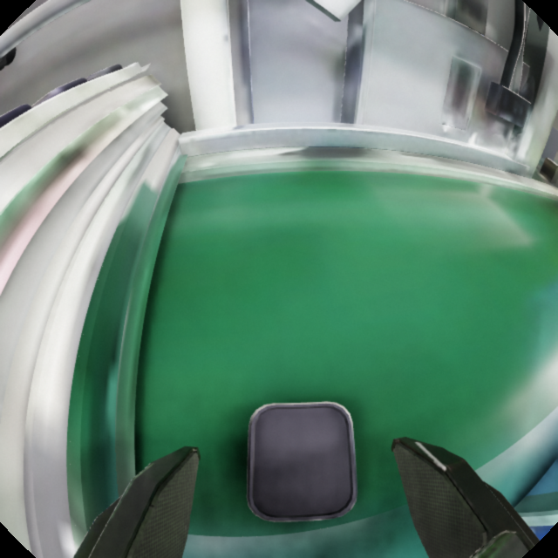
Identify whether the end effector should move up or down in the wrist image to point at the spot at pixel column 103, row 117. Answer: up
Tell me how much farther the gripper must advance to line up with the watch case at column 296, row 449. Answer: 1.0 cm
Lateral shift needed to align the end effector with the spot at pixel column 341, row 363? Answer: 2.3 cm right
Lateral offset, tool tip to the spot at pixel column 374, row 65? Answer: 10.1 cm right
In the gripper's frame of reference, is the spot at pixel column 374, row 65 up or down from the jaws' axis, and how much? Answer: 28.5 cm up
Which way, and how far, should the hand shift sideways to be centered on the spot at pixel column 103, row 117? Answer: 12.0 cm left
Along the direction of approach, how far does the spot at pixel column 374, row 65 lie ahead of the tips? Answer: 16.4 cm
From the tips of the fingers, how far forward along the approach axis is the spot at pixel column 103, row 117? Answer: 5.9 cm
